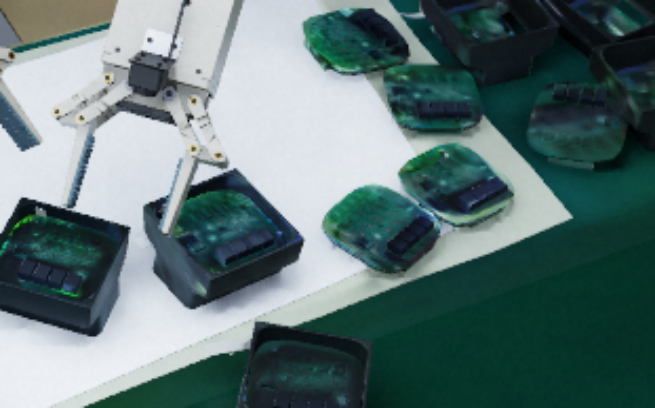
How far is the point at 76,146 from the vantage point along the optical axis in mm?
1417

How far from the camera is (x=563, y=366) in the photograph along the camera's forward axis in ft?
4.940

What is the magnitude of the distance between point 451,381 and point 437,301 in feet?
0.271

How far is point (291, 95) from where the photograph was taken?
5.554 ft

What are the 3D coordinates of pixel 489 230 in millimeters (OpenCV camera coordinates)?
(131, 21, 1604)

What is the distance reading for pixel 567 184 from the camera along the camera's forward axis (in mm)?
1660

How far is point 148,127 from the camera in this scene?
1.639 meters

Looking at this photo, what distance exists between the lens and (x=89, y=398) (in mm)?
1417

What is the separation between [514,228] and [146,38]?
1.211 feet

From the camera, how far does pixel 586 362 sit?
59.53 inches

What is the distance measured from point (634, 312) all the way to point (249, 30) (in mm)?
435

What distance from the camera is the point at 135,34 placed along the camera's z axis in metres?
1.417

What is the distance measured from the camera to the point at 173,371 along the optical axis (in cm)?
144.8

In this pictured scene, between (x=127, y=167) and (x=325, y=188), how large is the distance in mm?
162

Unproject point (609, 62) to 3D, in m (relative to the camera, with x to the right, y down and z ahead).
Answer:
(0.245, -0.123, 1.736)

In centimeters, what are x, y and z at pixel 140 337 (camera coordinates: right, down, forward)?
(-13.9, 9.9, 146.5)
